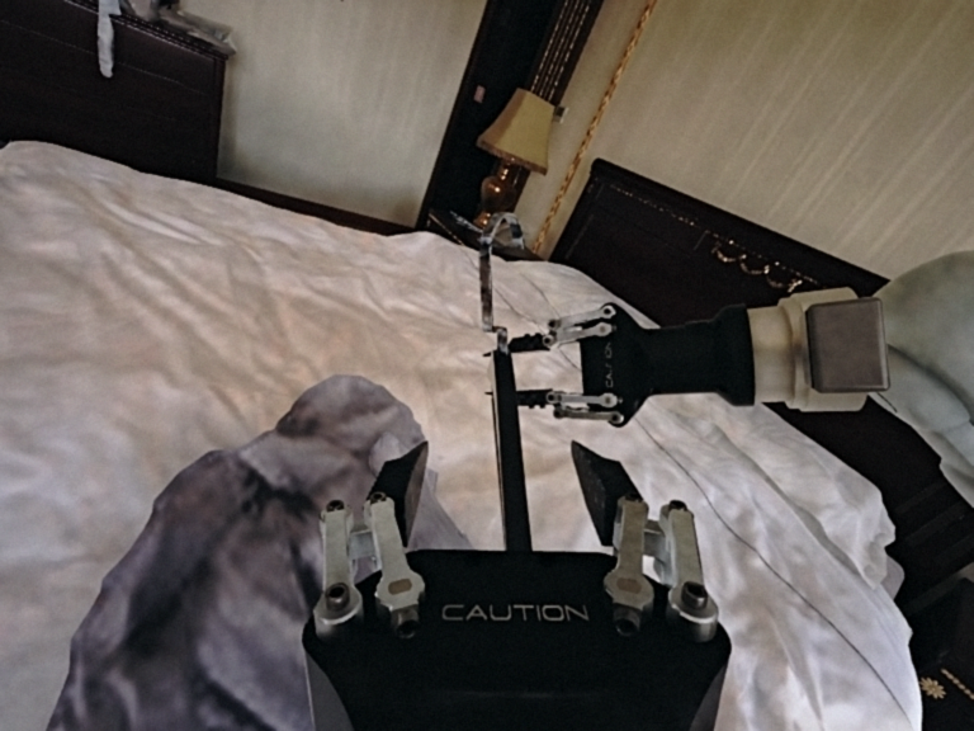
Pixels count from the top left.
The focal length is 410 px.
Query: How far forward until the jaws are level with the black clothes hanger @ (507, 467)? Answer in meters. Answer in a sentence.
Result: The forward offset of the black clothes hanger @ (507, 467) from the gripper's fingertips along the gripper's axis is 0.030 m.
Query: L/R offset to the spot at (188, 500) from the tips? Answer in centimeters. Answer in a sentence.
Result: To line the gripper up with the spot at (188, 500), it needs to move 31.3 cm to the left.
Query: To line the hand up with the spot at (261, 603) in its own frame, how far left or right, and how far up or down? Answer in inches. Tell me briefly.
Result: Shift 7.7 in to the left and 7.6 in down.
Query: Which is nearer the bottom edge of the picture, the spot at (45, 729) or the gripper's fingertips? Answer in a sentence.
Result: The spot at (45, 729) is closer to the bottom edge than the gripper's fingertips.
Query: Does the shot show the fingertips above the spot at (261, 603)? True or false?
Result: True.
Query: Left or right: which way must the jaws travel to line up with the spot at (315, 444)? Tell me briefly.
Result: The spot at (315, 444) lies to the gripper's left.
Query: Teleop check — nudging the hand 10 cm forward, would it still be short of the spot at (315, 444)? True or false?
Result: true
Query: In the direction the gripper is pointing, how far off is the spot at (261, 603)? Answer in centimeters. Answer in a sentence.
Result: In the pointing direction, the distance still to close between the jaws and the spot at (261, 603) is 9.4 cm.
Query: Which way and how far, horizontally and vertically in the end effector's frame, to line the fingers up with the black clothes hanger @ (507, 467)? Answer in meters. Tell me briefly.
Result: It's 0.006 m to the right and 0.030 m down.
